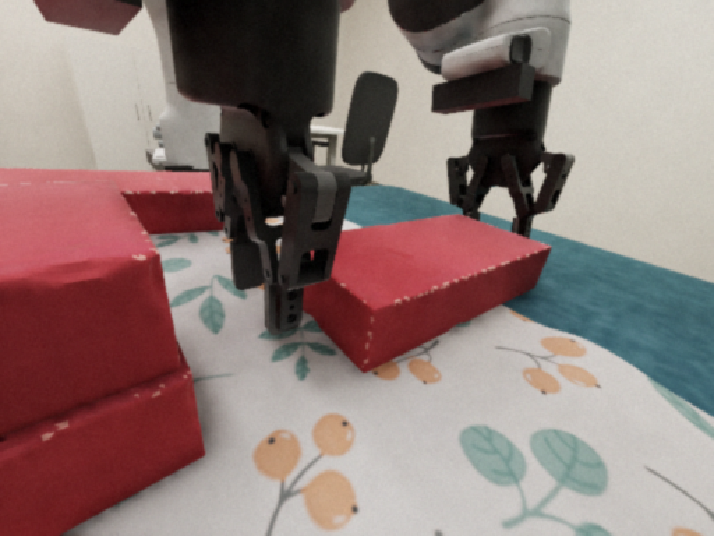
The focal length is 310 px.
For the log: distance between the red block @ (374, 288) and the surface at (23, 455), in mm? Leave out the unit.

153

Which of the surface at (331, 445) or the red block @ (374, 288) is the shorter distance from the camera?

surface at (331, 445)

What's the camera depth reading for the surface at (151, 201), in mm? Leave out the unit.

323

